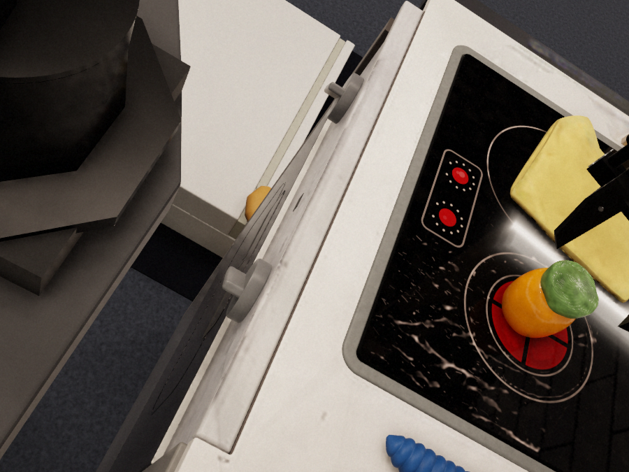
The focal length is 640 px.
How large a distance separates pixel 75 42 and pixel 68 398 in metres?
0.903

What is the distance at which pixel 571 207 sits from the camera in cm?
45.2

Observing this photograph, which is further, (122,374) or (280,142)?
(280,142)

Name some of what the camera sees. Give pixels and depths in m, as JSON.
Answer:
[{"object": "knob", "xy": [261, 271], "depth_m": 0.370}, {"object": "oven door", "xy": [254, 243], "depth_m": 0.519}]

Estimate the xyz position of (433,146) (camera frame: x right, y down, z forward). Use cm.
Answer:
(8.0, -6.0, 43.2)

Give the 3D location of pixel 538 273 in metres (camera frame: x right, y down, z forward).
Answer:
(0.129, 0.022, 0.372)

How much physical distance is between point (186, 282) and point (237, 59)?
45.3 centimetres

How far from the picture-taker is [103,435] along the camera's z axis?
1011mm

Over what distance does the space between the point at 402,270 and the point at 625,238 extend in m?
0.190

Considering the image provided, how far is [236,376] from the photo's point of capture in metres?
0.312

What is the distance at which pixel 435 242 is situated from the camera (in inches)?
15.55

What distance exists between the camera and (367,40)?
168.0 centimetres

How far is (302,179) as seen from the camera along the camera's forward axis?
0.504 meters

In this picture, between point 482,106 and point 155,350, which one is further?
point 155,350

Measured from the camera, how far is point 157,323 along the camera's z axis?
1.124 m

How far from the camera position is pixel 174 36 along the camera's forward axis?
36.4 centimetres

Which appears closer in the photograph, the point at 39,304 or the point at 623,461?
the point at 39,304

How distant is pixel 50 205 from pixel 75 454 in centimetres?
83.6
